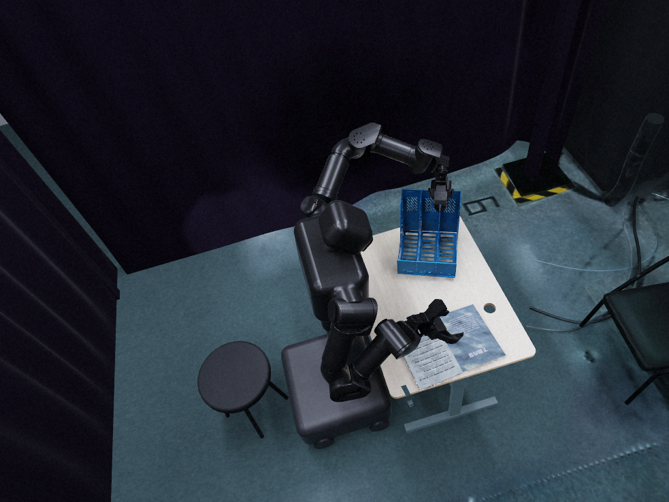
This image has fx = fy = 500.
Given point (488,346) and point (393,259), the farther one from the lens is point (393,259).
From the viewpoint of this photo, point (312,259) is 5.4 feet away.
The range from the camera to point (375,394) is 7.6 feet.
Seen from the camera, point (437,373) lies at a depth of 6.4 feet.
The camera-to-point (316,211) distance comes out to 5.9 feet.
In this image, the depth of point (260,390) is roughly 7.3 feet.
